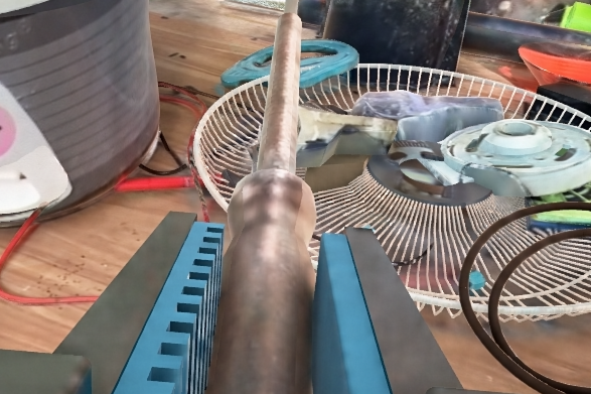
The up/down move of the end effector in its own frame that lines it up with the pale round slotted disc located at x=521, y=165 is 5.8 cm down.
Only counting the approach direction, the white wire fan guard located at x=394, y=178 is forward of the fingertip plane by 37.2 cm.
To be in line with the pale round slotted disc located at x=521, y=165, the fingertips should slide 16.6 cm right.
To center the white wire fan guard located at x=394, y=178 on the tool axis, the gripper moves 7.8 cm right and 6.7 cm down.
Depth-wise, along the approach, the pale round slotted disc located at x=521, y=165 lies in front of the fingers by 37.7 cm.
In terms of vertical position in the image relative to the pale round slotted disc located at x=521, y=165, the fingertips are further down.
